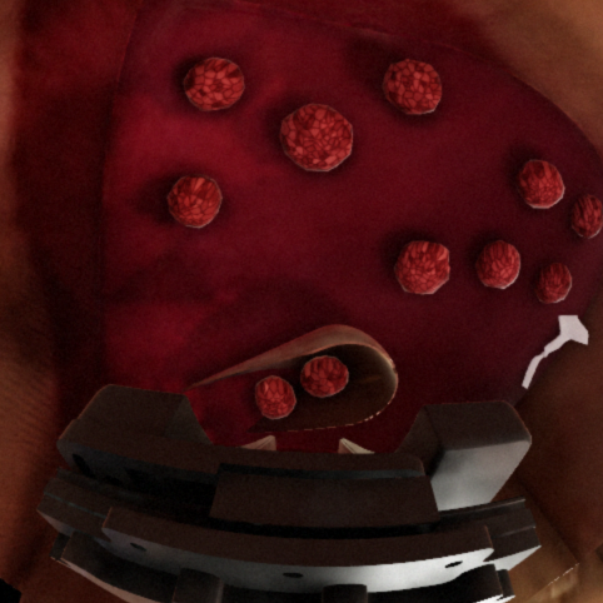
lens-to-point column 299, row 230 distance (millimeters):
155
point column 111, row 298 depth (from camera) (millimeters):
163
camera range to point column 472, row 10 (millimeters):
71
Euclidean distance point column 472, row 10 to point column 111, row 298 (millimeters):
230
